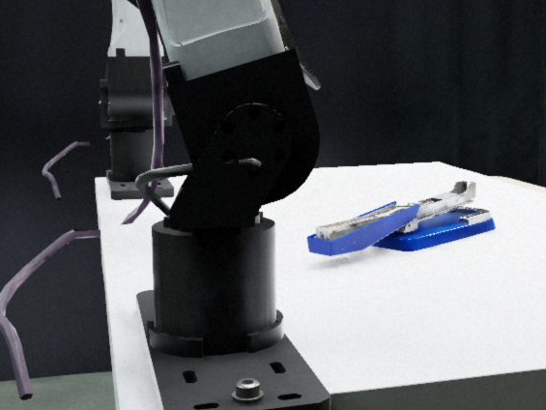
[request] Camera distance of the blue stapler located at (422, 215)?
[reply] 0.70 m
[request] What is the distance between pixel (407, 33) and the blue stapler located at (422, 215), measured point to point?
[reply] 1.62 m
[request] Am I right that pixel (358, 0) is closer to the camera than pixel (276, 118), or not? True or false?
[reply] false
[request] Could you estimate how far pixel (414, 209) is from the camera?
[reply] 0.68 m
[request] Is pixel (407, 33) more in the foreground than pixel (255, 340)? True or false?
[reply] false
[request] I'd like the distance from the camera to pixel (447, 124).
[reply] 2.30 m
[request] I want to know how far pixel (276, 118) is from pixel (304, 3).
[reply] 1.82 m
